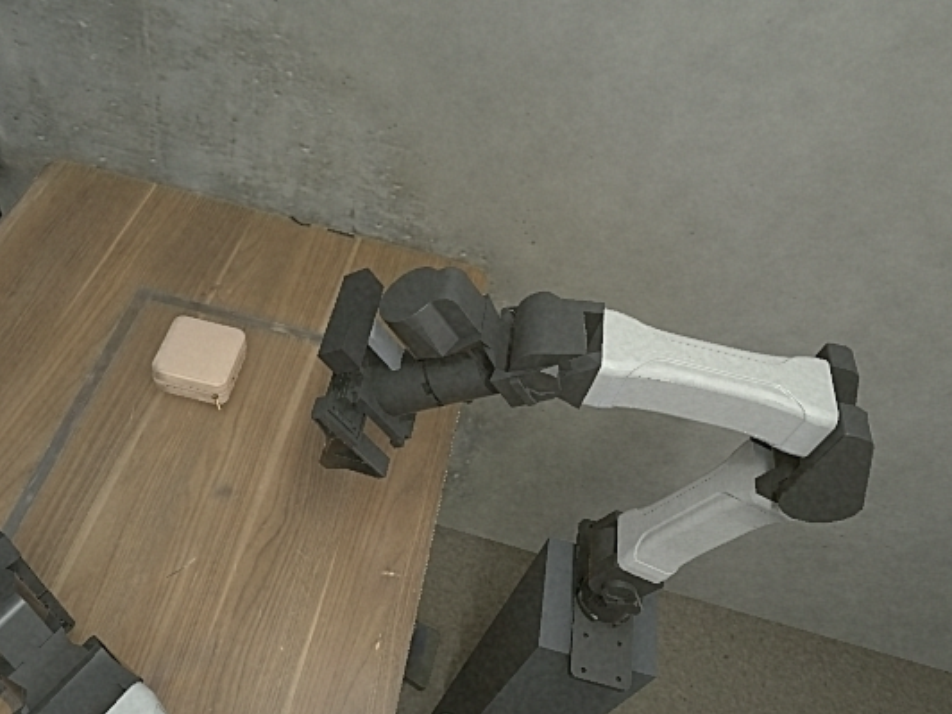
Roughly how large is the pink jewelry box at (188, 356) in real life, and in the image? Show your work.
True size ≈ 10.5 cm
Edge pixels: (160, 347), (238, 372)
Size in pixels = sqrt((238 - 160)^2 + (372 - 347)^2) = 82 px
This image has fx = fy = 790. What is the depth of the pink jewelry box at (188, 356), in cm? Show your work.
Distance from the camera = focal length * true size / size in pixels = 790 * 10.5 / 82 = 101.2 cm
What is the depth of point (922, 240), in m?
1.06
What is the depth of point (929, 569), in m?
1.61
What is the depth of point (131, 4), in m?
1.07
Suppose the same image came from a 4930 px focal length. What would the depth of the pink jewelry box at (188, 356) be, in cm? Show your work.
Distance from the camera = focal length * true size / size in pixels = 4930 * 10.5 / 82 = 631.3 cm
